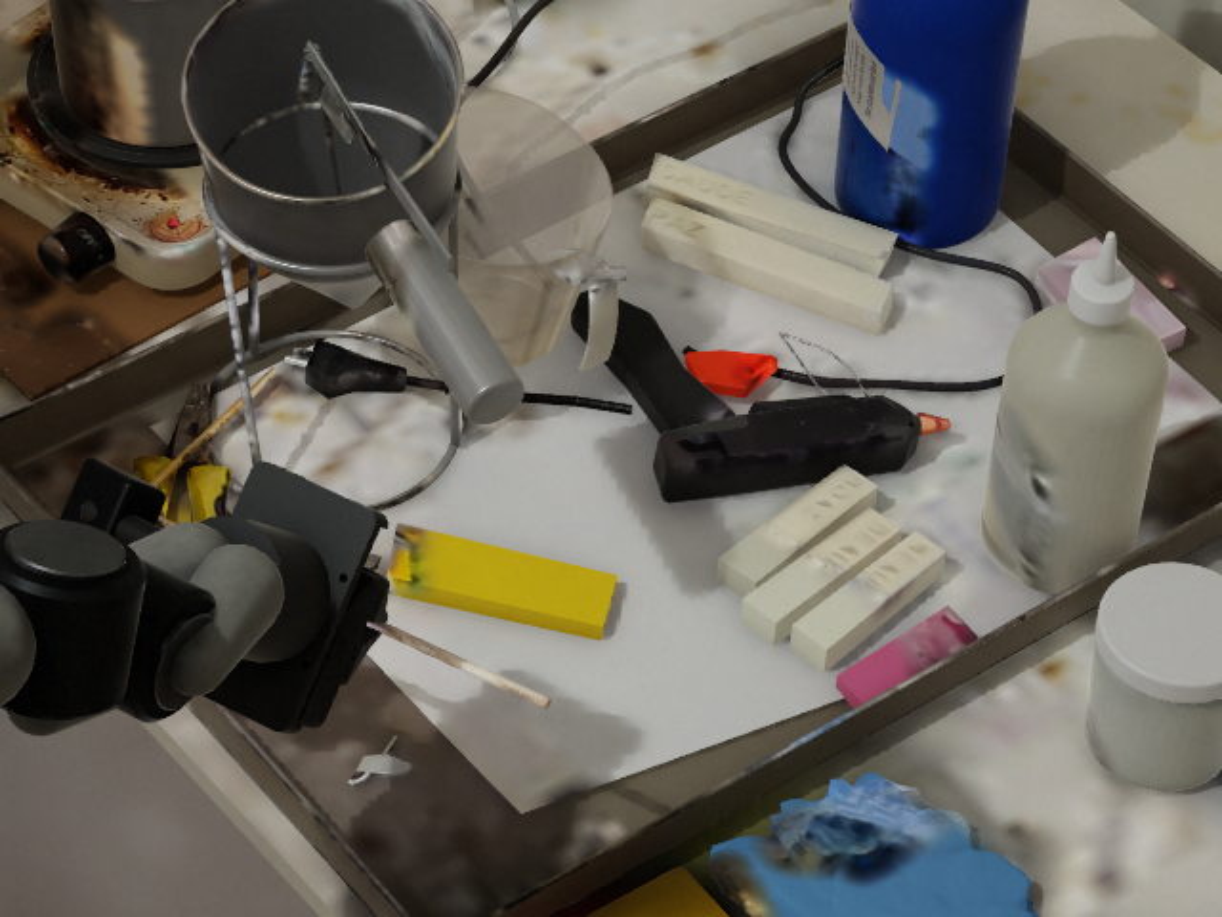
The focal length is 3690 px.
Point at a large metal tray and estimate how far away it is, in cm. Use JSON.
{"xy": [449, 837], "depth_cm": 172.2}
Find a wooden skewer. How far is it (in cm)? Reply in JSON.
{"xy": [527, 692], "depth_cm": 162.2}
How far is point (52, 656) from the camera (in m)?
1.40
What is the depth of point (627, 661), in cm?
179.8
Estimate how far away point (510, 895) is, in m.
1.70
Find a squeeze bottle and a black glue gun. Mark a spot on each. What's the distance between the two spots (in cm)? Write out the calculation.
Squeeze bottle: pixel (1070, 461), depth ≈ 176.9 cm
Black glue gun: pixel (688, 404), depth ≈ 189.4 cm
Gap in the image plane ≈ 18.3 cm
Depth gap = 189.4 - 176.9 = 12.5 cm
Straight-line distance = √(gap in the image plane² + depth gap²) = √(18.3² + 12.5²) = 22.2 cm
